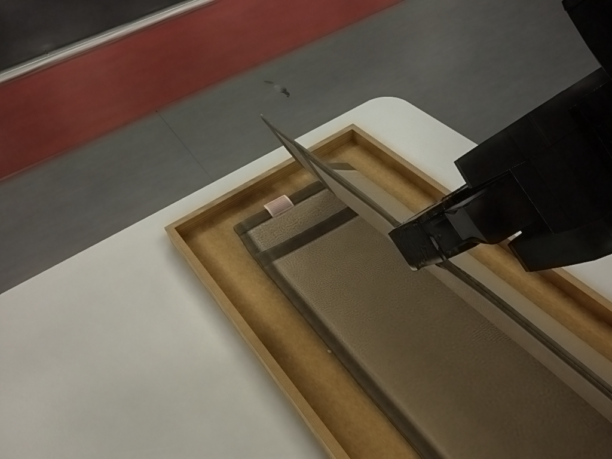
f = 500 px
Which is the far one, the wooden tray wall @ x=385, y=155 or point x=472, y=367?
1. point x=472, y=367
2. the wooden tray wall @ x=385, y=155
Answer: 2.
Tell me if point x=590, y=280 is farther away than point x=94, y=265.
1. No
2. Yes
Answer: 1.
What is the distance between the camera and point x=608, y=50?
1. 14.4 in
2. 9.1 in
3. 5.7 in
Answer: 3.
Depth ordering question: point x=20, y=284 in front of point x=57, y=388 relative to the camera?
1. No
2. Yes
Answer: 1.
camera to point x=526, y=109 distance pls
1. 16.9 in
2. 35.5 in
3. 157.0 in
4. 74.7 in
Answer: 4.
